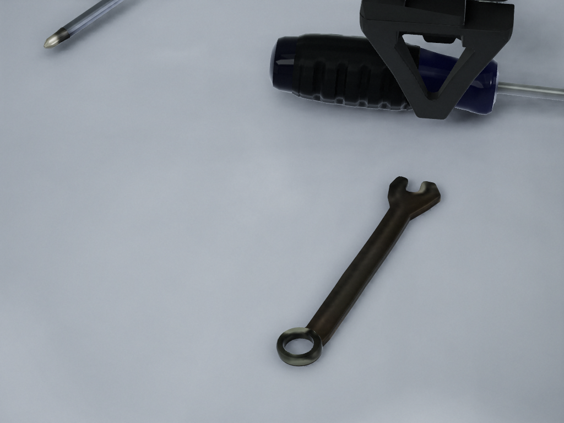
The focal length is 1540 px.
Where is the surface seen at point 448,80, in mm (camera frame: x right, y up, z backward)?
(78, 61, -720)

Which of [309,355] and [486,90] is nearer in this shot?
[309,355]

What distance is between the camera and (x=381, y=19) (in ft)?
2.222

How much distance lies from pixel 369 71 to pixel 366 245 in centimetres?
9.7

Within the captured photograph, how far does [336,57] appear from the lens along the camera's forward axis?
0.753m

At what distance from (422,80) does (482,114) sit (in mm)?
51

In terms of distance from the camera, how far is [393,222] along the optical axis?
71.4 cm

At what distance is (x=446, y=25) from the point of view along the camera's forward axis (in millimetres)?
674

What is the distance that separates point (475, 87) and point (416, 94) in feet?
0.132

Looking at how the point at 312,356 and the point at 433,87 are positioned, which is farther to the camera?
the point at 433,87

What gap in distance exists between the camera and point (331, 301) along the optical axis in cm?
68.0

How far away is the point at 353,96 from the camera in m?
0.758

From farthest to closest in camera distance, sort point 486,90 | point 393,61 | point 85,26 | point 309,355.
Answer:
1. point 85,26
2. point 486,90
3. point 393,61
4. point 309,355

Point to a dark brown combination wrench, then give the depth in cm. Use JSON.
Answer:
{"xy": [386, 233], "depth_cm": 70.9}

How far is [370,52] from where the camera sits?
2.471 ft

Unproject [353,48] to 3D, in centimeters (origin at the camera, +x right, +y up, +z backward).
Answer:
(3.5, 8.0, -75.5)

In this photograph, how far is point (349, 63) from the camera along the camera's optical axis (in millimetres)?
752

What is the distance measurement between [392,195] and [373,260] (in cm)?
4.3
